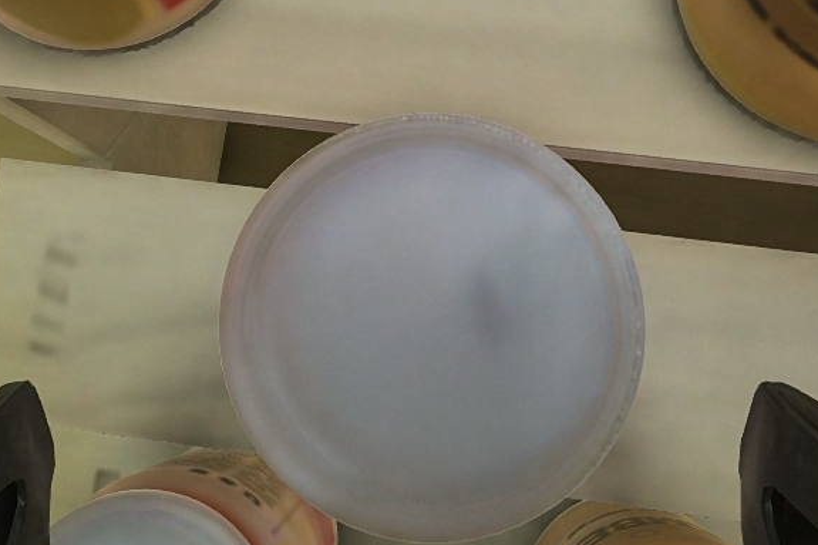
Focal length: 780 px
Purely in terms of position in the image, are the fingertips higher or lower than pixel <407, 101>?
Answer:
Lower.
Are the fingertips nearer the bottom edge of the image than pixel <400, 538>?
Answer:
No.
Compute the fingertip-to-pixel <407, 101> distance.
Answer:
2.7 inches.
